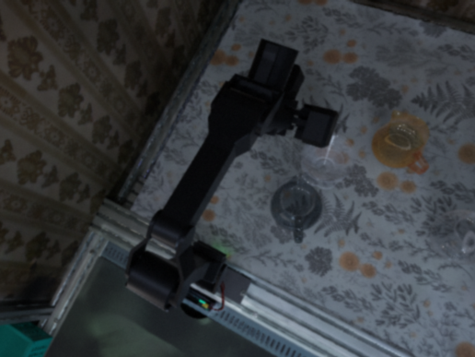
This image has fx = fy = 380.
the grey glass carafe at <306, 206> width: 10.8 cm
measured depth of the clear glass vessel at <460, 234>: 76.9 cm
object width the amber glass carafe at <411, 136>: 10.1 cm
